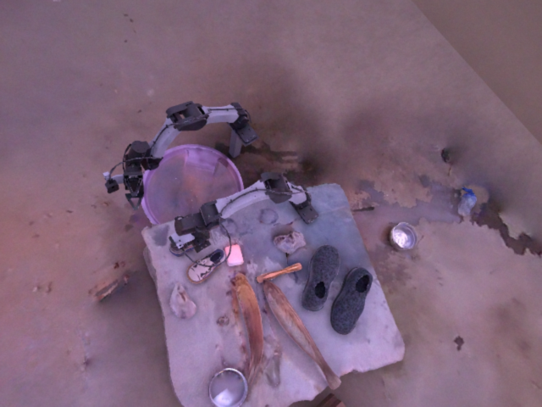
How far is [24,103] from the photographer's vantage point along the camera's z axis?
1932 mm

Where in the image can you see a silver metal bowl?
(405, 240)

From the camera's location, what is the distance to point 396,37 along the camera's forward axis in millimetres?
2531

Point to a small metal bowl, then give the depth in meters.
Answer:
(230, 393), 1.410 meters

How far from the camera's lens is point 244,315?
4.760 feet

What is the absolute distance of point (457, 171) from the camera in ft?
7.519

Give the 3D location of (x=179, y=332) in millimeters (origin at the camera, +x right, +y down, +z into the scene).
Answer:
(-348, 493, 1448)

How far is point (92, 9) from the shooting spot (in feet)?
7.124

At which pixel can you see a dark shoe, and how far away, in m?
[351, 287], 1.523 m

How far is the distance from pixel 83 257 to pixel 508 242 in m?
2.294

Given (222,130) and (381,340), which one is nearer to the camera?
(381,340)

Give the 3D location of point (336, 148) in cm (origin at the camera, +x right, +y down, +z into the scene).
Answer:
(37.9, -31.5, 218.9)

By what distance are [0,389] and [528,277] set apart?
2663mm

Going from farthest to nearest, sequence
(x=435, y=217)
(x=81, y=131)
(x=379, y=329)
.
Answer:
(x=435, y=217) → (x=81, y=131) → (x=379, y=329)

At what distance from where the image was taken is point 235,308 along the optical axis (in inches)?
59.36

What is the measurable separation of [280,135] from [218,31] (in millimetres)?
754

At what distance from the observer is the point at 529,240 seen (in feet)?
7.322

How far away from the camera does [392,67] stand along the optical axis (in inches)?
96.37

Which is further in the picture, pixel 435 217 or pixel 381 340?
pixel 435 217

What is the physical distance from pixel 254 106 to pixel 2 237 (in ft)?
4.608
